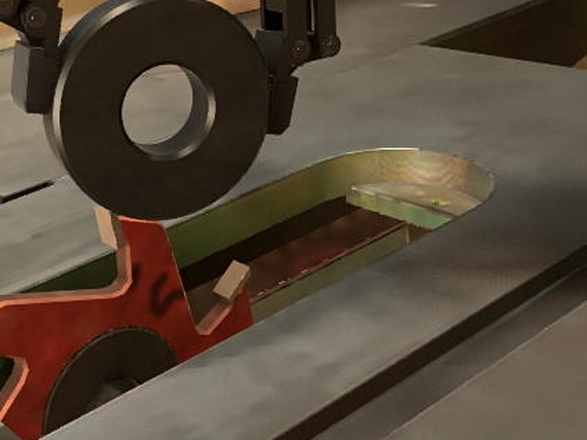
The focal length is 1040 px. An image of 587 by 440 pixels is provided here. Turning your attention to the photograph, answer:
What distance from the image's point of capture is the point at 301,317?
0.370 meters

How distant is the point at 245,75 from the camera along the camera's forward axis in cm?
30.8

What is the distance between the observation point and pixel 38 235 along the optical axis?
0.446m

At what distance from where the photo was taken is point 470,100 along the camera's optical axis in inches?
22.52

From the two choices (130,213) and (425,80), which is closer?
(130,213)

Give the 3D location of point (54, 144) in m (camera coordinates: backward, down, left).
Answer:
(-0.292, -0.021, 0.068)

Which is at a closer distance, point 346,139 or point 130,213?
point 130,213

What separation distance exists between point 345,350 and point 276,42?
0.104 metres

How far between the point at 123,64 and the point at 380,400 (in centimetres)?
13.3

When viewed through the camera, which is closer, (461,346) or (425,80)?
(461,346)

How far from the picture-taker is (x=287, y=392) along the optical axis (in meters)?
0.328

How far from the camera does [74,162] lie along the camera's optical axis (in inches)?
11.47

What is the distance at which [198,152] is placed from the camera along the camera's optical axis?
1.011ft

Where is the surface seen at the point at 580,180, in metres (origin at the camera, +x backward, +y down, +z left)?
(-0.464, -0.017, -0.120)

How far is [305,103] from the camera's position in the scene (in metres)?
0.589

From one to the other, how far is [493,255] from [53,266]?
172 millimetres

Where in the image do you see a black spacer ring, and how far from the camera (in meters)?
(182, 191), 0.310 meters

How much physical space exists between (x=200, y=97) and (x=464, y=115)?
0.870ft
